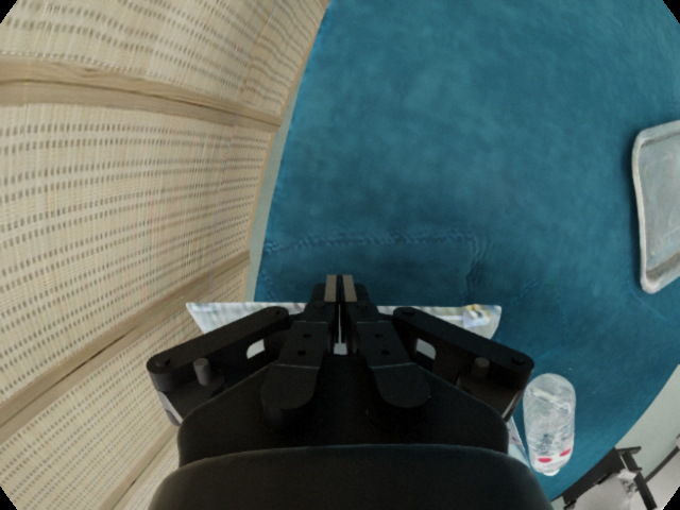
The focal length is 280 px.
| the surface at (298,368) camera depth (cm) | 6.5 |
| the large clear bottle near (554,391) vs the surface at (304,312) farther | large clear bottle near (554,391) |
| the surface at (346,370) distance to camera (cm) | 7.7 |
| the surface at (207,340) depth value (cm) | 8.6 |
| the large clear bottle near (554,391) ↔ the surface at (298,368) distance (cm) | 31.9 |
| depth of the surface at (296,357) (cm) | 7.3 |
| lens-to-surface at (362,389) distance (cm) | 6.9 |
